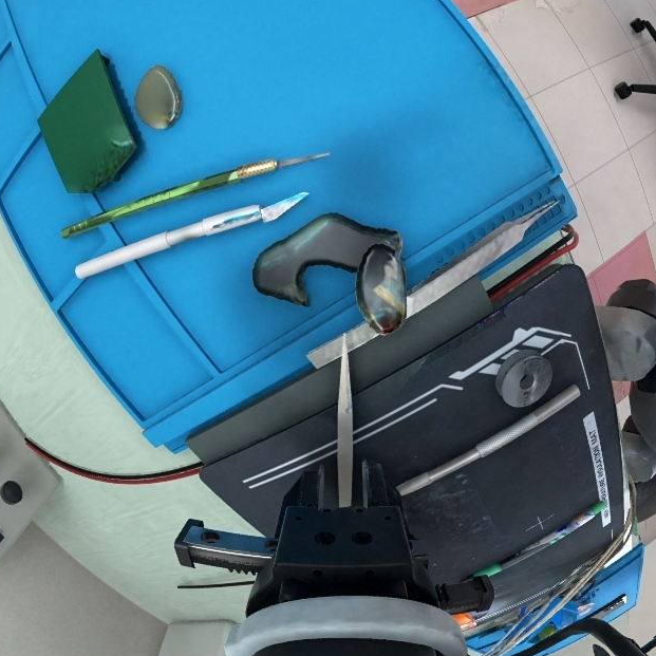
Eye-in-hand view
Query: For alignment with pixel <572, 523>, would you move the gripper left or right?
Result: For pixel <572, 523>, it's right.
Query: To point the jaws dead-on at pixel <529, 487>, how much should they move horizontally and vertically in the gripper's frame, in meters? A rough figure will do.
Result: It's 0.13 meters right and 0.04 meters down in the gripper's frame.
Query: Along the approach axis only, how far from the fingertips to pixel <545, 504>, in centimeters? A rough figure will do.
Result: It's 2 centimeters.
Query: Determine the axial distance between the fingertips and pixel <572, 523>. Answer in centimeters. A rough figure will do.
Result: Roughly 2 centimeters.
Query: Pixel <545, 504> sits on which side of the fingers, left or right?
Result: Hmm, right.
